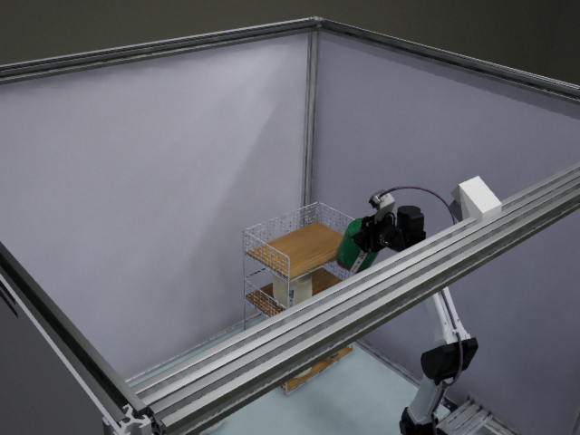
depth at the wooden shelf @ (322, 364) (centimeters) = 204
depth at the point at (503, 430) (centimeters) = 184
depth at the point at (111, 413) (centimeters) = 53
